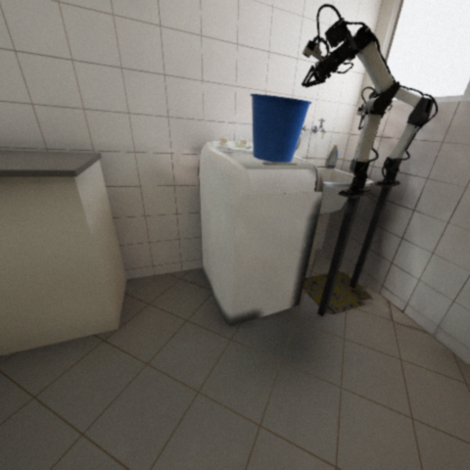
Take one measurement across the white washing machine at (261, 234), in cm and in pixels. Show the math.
Actual size ≈ 75.8 cm
Edge pixels: (200, 234), (315, 234)
Size in the image = 315 - 200 = 115 px
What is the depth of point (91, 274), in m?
1.065
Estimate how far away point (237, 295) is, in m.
1.210
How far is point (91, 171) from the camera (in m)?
1.093
